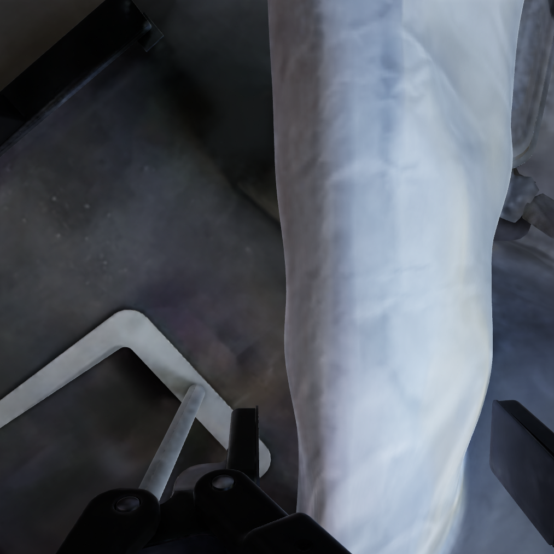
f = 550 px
(1) Work out how far the black desk seen at (61, 64) is from the camera's viewpoint. (in centimetres)
Solution: 81.9 centimetres
(2) distance camera the small side table seen at (189, 381)
(in centimetres)
Solution: 98.0 centimetres
(3) Range to point (59, 109)? (in centimetres)
Solution: 90.1 centimetres
(4) How far off is point (438, 7) from whoever took this picture? (in centimetres)
Solution: 17.8 centimetres
(5) whether point (441, 488) is farther from the viewer than point (139, 115)
Return a boolean.
Solution: false
(6) how far between point (139, 115) and the small side table seen at (189, 381)
(in centimetres)
Solution: 46.0 centimetres
